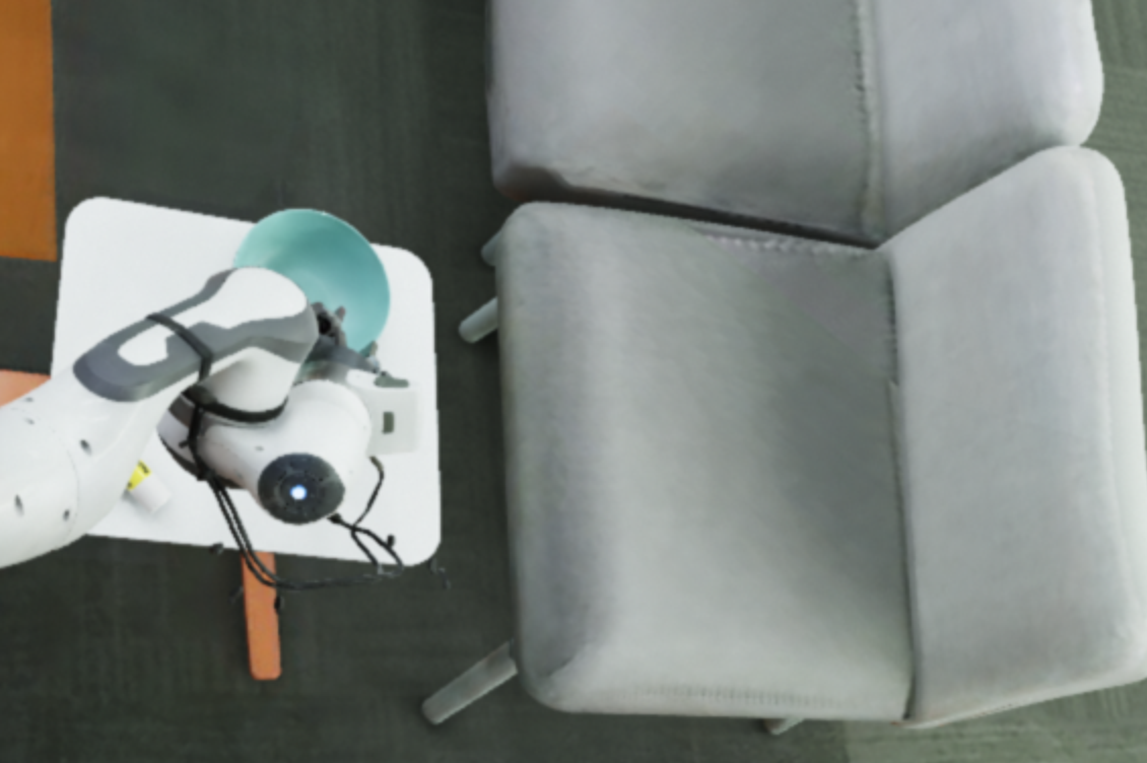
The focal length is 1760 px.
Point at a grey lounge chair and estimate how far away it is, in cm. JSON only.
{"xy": [670, 364], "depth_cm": 225.8}
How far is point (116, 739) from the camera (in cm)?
229.5
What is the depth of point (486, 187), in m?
2.755
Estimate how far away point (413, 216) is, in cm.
268.7
